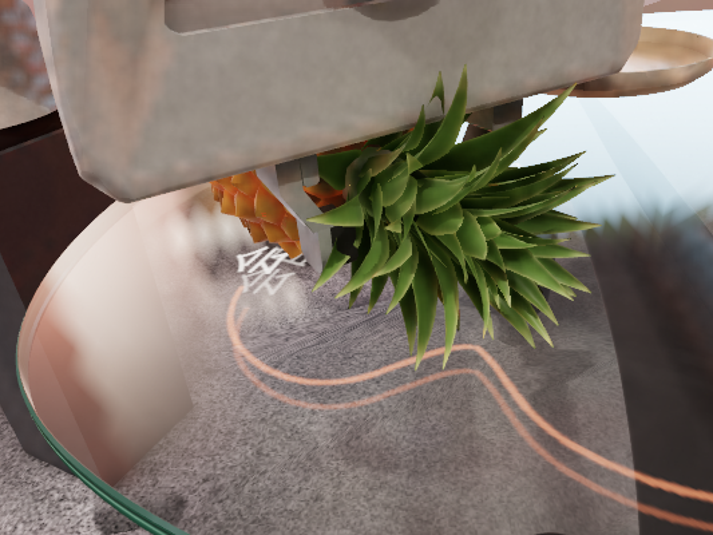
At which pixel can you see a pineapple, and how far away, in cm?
(447, 225), 17.4 cm

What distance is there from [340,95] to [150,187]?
5.9 centimetres

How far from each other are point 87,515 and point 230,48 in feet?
2.066

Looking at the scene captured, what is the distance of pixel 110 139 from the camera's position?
0.145 m

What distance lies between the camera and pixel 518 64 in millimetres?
197

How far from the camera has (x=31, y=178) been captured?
51.7cm

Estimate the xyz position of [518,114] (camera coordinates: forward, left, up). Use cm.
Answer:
(21.7, -5.9, 5.6)

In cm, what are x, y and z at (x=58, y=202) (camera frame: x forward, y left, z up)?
(54.4, 26.8, 5.8)

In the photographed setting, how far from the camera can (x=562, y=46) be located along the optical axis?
20.3 cm

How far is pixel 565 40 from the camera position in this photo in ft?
0.666

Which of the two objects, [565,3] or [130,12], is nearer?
[130,12]

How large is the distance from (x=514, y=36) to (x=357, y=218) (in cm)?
7.8

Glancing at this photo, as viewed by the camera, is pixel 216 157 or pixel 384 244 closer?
pixel 216 157

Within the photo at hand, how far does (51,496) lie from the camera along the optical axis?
2.168 ft

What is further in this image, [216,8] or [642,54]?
[642,54]

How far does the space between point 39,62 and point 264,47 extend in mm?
465

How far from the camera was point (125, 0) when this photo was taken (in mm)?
134

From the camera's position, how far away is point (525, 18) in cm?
19.1
